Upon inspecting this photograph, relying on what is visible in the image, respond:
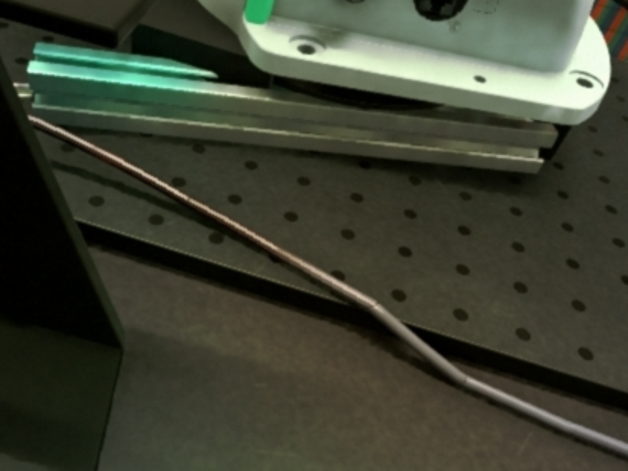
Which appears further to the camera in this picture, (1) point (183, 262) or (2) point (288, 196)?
(2) point (288, 196)

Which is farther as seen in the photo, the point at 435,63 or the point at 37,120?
the point at 435,63

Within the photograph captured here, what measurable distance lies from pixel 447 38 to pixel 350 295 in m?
0.128

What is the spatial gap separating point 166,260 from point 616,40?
1.074 meters

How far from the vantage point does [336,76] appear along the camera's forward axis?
265mm

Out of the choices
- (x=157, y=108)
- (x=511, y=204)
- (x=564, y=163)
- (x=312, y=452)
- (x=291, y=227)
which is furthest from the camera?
(x=564, y=163)

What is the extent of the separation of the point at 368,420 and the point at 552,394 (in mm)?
78

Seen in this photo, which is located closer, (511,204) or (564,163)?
(511,204)

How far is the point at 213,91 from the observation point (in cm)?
26.7

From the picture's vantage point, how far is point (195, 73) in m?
0.277

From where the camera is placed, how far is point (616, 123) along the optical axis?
38.3 centimetres

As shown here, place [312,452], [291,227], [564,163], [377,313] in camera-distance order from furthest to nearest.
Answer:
[564,163], [291,227], [377,313], [312,452]

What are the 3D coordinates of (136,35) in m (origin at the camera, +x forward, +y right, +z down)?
(0.275, -0.081, -0.091)

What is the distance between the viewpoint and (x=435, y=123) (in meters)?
0.292

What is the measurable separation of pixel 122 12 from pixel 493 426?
0.192 meters

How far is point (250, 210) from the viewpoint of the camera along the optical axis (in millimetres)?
258

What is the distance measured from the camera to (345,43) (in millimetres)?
275

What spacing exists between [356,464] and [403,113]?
0.527 feet

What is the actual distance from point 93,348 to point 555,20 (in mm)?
230

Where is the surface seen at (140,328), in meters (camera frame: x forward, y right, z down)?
(0.221, -0.063, 0.034)

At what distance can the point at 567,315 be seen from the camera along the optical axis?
0.256m

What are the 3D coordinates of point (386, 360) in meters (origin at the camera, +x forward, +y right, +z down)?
(0.235, 0.028, 0.048)

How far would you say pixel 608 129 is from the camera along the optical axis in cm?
37.5
